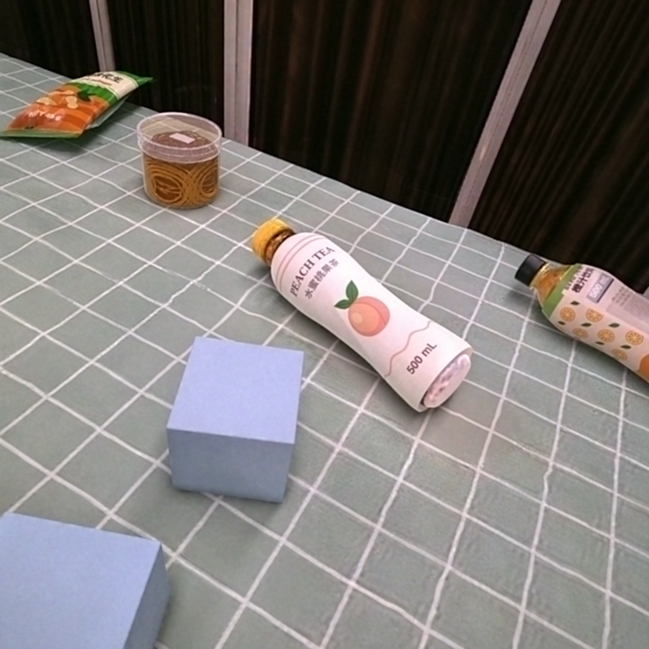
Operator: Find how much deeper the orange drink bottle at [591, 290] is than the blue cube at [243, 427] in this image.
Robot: 168 millimeters
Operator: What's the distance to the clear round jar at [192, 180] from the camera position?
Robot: 507 millimeters
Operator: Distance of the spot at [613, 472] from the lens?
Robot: 373 millimeters
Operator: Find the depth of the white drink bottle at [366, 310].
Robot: 378 millimeters
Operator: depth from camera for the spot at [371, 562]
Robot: 298 millimeters
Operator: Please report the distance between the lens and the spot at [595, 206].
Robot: 750 millimeters
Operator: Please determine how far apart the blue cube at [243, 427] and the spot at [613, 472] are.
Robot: 290 millimeters
